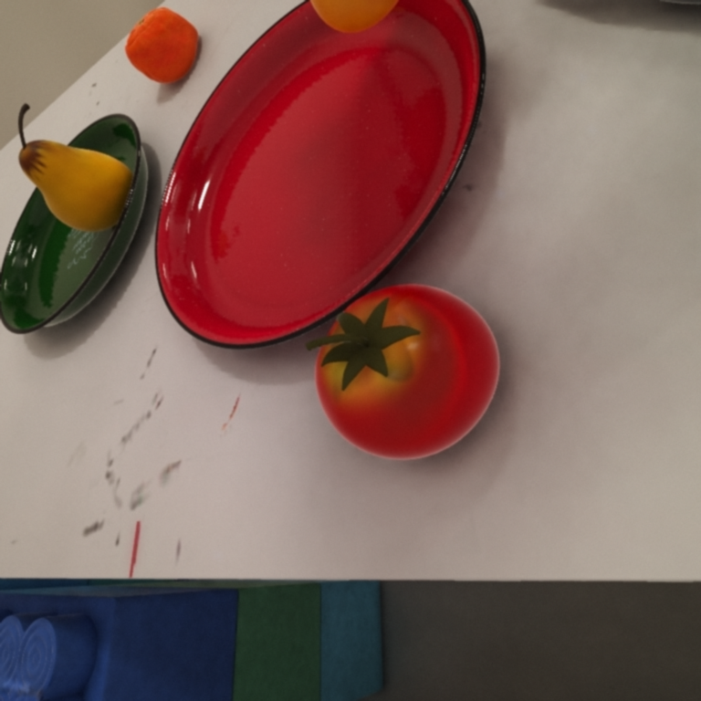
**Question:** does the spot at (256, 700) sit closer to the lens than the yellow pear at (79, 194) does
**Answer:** no

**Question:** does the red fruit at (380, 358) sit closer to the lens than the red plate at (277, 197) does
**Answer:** yes

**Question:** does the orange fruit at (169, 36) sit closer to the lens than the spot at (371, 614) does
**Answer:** yes

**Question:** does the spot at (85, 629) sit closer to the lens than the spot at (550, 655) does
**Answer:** yes

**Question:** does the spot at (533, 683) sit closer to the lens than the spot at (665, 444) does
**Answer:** no

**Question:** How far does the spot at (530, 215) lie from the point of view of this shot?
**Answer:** about 23.5 cm

